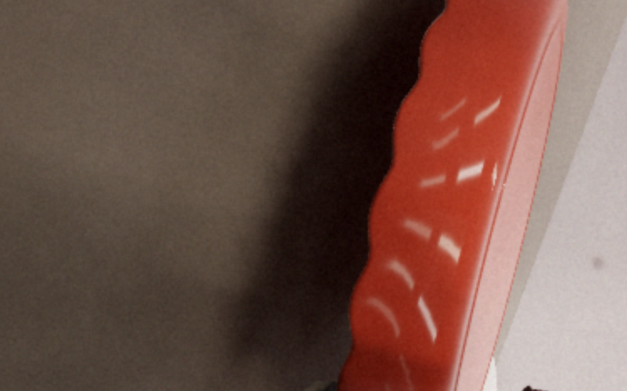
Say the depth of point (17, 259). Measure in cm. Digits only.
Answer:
10.5
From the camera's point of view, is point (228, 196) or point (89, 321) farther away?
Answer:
point (228, 196)
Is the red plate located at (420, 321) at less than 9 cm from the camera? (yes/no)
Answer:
no
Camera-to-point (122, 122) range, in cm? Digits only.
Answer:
11.4
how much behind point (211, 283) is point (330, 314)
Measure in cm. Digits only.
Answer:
5.0
